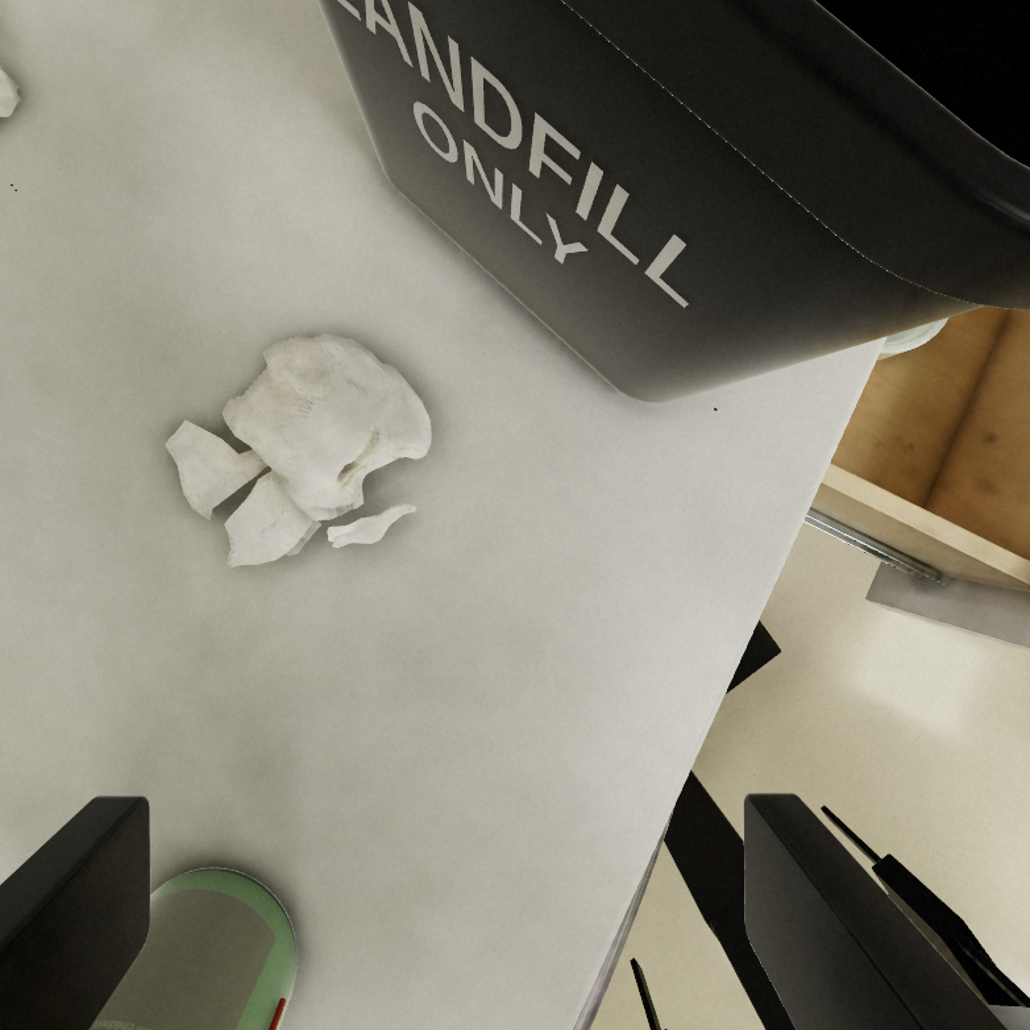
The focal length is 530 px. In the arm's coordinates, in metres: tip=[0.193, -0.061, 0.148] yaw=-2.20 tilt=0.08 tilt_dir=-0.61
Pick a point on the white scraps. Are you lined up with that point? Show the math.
White scraps: at (347, 414)
Going straight down, the gripper lands at: (467, 616)
Offset right in the image: about -0.043 m
Offset up in the image: about 0.078 m
Image right, in the arm's axes = (cos(yaw), sin(yaw)) = (cos(-2.20), sin(-2.20)) = (-0.589, -0.808)
Image up, in the arm's axes = (-sin(yaw), cos(yaw)) = (0.808, -0.589)
Move = offset right * image right + offset up * image up = -0.043 * (-0.589, -0.808) + 0.078 * (0.808, -0.589) = (0.088, -0.011) m
Goal = tip + move = (0.193, -0.061) + (0.088, -0.011) = (0.281, -0.072) m
Distance to move = sqrt(0.088^2 + (-0.011)^2) = 0.089 m
Lined up (within 0.02 m)? 0.089 >= 0.02, so no
